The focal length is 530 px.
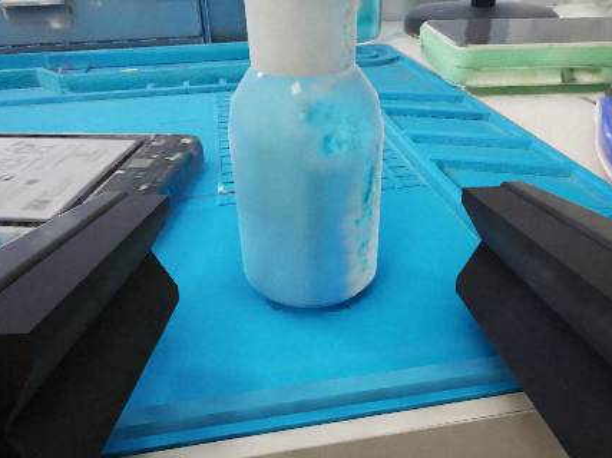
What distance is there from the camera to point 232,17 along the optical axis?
0.343m

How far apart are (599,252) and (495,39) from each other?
228mm

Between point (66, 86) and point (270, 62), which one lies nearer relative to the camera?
point (270, 62)

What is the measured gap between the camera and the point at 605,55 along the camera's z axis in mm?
253

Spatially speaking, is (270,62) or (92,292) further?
(270,62)

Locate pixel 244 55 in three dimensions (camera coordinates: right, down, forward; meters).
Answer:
(-0.039, -0.112, 0.340)

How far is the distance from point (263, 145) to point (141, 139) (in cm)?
10.5

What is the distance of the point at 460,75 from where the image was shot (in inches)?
10.15

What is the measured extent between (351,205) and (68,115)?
19.3 centimetres

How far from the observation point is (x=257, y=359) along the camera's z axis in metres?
0.105

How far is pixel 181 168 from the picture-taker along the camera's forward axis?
0.166 m

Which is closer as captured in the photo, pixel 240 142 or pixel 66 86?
pixel 240 142

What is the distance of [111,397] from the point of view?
0.069m

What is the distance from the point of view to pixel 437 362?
102mm

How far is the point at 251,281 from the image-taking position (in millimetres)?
120

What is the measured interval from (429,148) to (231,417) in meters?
0.140

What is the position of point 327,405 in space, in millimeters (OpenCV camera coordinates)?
(4, 31, 93)
